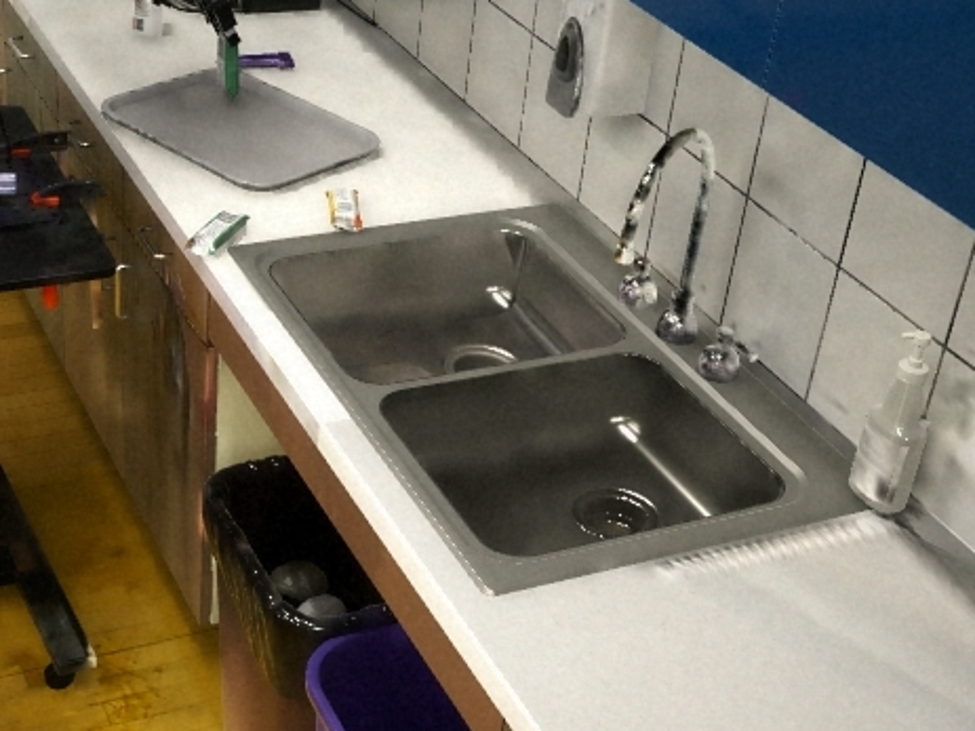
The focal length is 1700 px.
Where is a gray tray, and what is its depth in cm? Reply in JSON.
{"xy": [272, 159], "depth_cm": 272.4}
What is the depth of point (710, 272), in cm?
237.5
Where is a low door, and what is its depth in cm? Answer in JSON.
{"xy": [177, 420], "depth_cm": 280.8}
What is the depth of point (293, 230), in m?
2.53
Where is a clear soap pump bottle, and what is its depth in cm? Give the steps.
Location: (900, 424)
Edge pixels: (861, 436), (922, 453)
Apparent size = sqrt((922 - 861)^2 + (453 - 436)^2) = 63 px
True size: about 7.4 cm
Distance from the camera = focal length * true size / apparent size = 1700 * 7.4 / 63 = 199.7 cm
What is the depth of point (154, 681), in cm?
290.8
